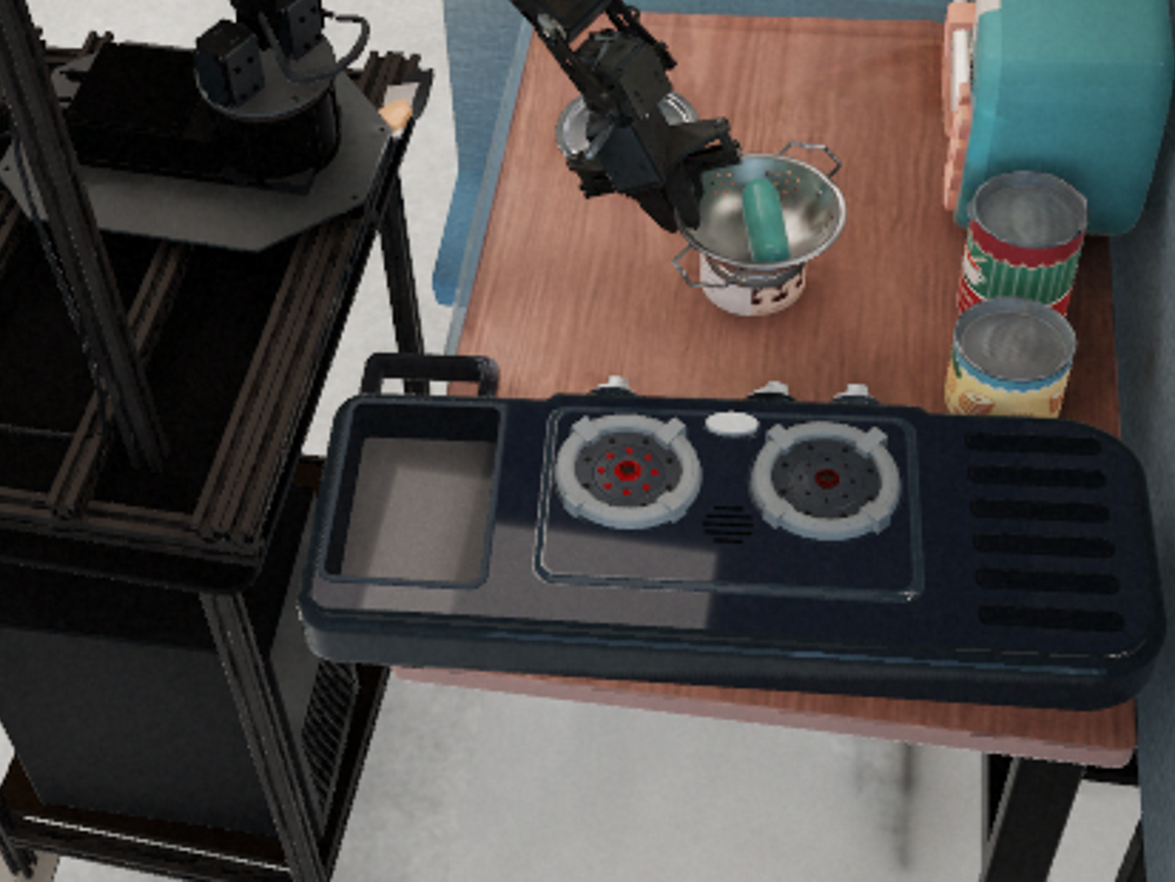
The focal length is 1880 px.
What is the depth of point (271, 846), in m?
1.61
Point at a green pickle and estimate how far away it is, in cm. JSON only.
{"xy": [763, 211], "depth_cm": 113.0}
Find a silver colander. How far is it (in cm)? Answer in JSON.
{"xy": [817, 214], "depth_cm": 113.8}
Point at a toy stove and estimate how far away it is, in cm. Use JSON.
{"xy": [817, 519], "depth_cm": 102.7}
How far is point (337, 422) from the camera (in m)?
1.13
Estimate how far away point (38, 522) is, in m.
1.24
